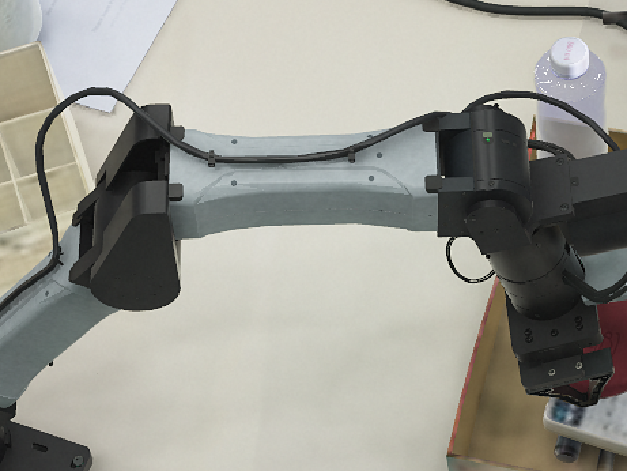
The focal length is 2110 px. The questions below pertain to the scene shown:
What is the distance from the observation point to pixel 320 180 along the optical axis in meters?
1.401

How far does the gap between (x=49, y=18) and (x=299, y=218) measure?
685mm

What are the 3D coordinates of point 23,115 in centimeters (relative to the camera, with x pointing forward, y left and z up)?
(194.0, 26.6, 11.1)

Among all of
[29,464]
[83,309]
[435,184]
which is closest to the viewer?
[435,184]

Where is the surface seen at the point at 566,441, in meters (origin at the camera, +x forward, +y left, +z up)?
(1.694, -0.204, -0.166)

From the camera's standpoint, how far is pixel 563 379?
1.530m

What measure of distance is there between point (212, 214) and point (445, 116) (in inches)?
6.71

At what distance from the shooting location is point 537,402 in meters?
1.740

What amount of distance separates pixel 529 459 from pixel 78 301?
0.421 m

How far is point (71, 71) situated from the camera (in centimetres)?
199.6

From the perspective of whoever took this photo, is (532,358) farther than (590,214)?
Yes

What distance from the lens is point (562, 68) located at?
1.634 meters

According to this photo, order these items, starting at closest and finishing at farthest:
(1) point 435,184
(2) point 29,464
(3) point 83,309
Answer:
(1) point 435,184 < (3) point 83,309 < (2) point 29,464

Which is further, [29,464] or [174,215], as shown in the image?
[29,464]

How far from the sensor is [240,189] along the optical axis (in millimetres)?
1403

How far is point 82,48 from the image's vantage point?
201.1 centimetres

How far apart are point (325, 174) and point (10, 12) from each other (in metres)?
0.643

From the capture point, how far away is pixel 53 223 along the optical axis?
1504 millimetres

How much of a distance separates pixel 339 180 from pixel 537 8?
61.8 centimetres

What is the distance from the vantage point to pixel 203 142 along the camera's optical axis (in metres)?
1.420

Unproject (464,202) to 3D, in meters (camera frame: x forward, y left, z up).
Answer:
(1.401, -0.100, 0.022)

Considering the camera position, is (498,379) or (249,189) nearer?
(249,189)

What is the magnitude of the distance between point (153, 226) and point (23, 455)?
0.414 m
